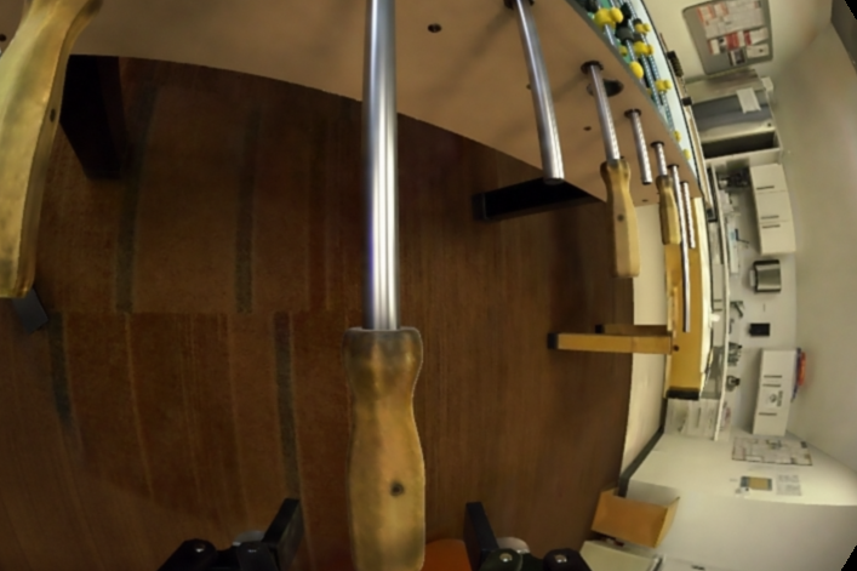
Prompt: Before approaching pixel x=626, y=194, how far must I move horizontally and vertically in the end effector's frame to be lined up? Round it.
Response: right: 24 centimetres, then up: 21 centimetres

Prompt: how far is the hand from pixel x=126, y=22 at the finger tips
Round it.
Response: approx 45 centimetres

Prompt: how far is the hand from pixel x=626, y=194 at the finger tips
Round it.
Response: approx 35 centimetres

